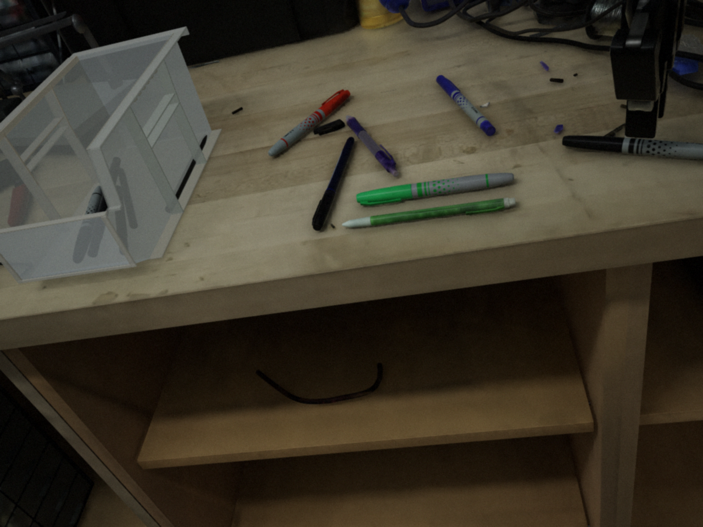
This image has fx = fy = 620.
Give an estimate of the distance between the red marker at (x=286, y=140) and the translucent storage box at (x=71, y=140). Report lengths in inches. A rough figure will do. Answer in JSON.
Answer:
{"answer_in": 9}
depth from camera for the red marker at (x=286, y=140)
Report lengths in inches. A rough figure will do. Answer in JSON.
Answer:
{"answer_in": 26}
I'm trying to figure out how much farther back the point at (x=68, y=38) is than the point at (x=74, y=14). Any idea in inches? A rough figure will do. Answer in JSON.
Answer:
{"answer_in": 8}
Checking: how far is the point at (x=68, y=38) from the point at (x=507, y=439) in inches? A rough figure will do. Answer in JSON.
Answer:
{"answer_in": 37}
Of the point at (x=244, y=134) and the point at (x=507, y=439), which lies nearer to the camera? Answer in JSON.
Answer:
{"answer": "point at (x=244, y=134)"}
